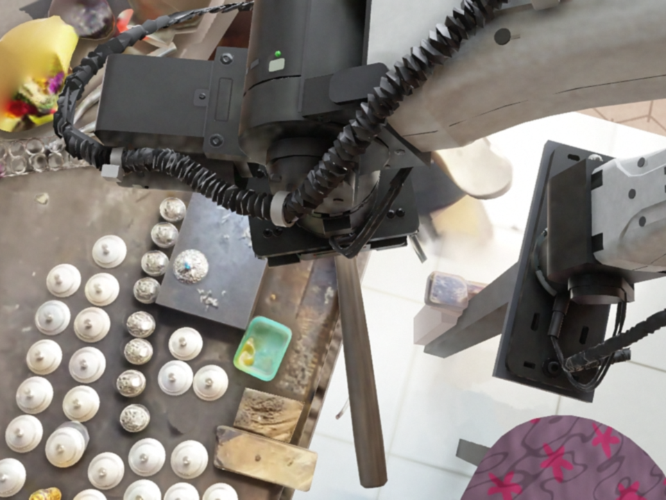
Estimate how far from the lens the wooden block @ 254,450 is.
51.8 centimetres
Tell me the distance from the camera to the white lid @ 7,473.
52.8 centimetres
Tell me the distance from the camera to the spot at 561,297.
51.8 centimetres
Depth reading at the spot at 268,137?
23.9 centimetres
Let me check the distance from the wooden block @ 254,450 to the white lid @ 7,473.
19.1 centimetres
From where this photo was taken, how far away is the spot at 274,112?
22.8 centimetres
Estimate how far from the lens the spot at 656,246 is.
36.1 centimetres
Let me know the depth of the spot at 316,8.
23.2 centimetres
